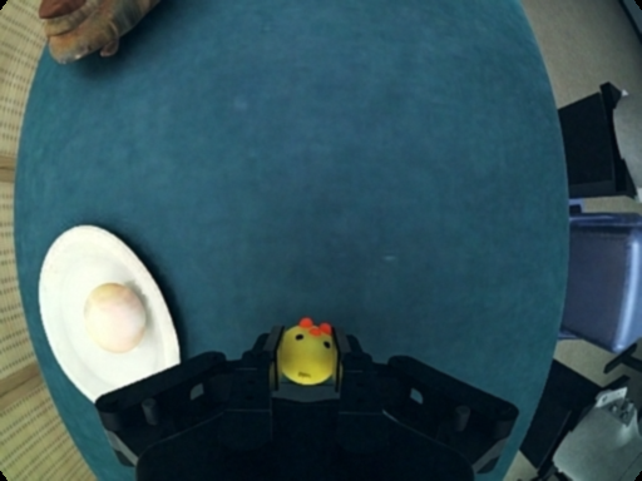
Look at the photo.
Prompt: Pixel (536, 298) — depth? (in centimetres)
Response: It's about 22.1 centimetres away.

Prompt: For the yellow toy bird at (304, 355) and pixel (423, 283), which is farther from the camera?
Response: Pixel (423, 283) is deeper.

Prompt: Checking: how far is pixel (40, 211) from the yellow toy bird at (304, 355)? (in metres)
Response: Best guess: 0.350 metres.

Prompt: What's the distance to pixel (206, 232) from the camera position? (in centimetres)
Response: The camera is 20.9 centimetres from pixel (206, 232).

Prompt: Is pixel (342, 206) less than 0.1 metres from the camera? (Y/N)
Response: N.

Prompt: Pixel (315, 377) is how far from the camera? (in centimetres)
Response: It's 12.3 centimetres away.

